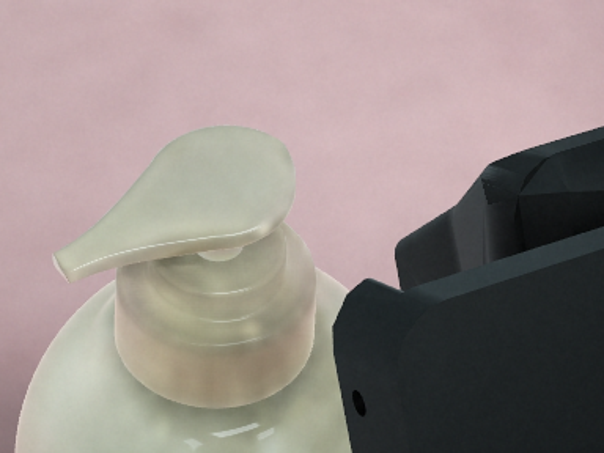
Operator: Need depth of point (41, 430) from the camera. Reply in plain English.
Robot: The depth is 0.383 m.
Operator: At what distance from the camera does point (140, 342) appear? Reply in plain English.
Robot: Somewhere near 0.363 m.
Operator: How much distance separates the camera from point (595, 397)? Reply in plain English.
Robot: That's 0.201 m.
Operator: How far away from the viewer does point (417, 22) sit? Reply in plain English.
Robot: It's 0.632 m away.
